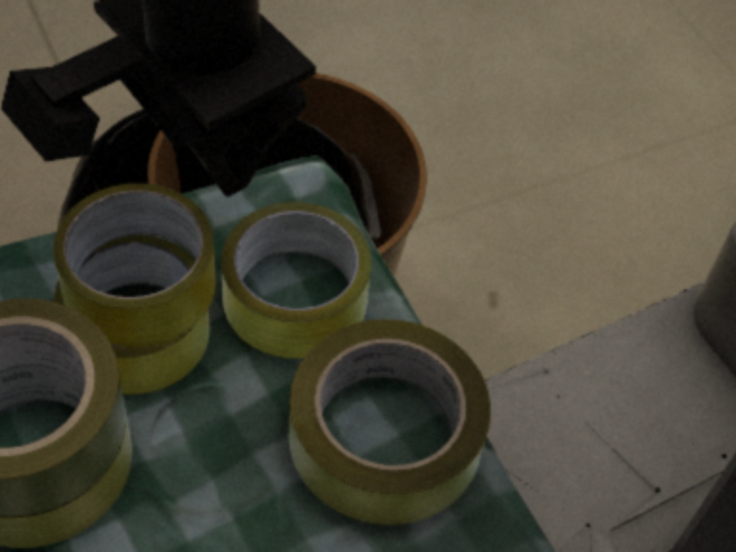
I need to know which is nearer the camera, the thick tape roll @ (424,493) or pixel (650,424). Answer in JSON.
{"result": "thick tape roll @ (424,493)"}
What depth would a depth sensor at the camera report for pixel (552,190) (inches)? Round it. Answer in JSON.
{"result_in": 56}
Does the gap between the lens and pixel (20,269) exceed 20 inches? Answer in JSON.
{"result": true}
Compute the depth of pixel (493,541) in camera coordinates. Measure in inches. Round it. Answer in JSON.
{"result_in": 27}
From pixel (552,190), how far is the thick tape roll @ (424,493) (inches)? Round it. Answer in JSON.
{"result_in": 32}
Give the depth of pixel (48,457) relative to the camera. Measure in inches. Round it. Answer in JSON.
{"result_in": 24}
